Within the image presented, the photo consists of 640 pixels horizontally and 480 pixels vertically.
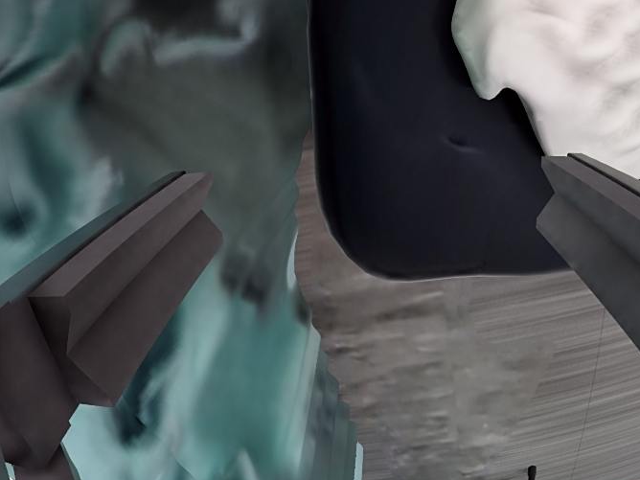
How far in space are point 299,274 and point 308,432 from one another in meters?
0.323

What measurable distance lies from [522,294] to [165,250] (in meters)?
0.876

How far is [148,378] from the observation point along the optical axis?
0.339 meters

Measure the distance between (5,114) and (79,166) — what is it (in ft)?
0.241

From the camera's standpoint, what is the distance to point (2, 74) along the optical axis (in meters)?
0.218

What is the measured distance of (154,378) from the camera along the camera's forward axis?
344 millimetres

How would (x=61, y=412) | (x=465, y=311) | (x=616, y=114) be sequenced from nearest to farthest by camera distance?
(x=61, y=412), (x=616, y=114), (x=465, y=311)

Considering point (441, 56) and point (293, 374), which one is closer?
point (441, 56)

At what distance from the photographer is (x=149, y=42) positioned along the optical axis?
0.321 metres

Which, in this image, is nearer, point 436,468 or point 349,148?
point 349,148

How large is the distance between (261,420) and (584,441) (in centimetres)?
111.0

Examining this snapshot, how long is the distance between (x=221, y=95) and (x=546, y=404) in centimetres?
106.8

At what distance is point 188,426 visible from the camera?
36.2 centimetres

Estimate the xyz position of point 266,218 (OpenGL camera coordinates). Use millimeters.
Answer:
(-69, 27, -557)

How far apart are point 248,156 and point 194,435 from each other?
0.293m

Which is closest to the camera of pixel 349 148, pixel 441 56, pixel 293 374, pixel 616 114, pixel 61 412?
pixel 61 412

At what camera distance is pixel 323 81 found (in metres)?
0.308

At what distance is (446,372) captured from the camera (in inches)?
37.25

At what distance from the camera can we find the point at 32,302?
51 millimetres

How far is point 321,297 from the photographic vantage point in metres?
0.881

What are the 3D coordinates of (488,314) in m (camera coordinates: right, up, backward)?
(0.355, -0.159, -0.860)

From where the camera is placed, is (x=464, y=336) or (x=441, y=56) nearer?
(x=441, y=56)

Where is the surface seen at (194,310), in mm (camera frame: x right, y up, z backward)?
(-122, -66, -401)
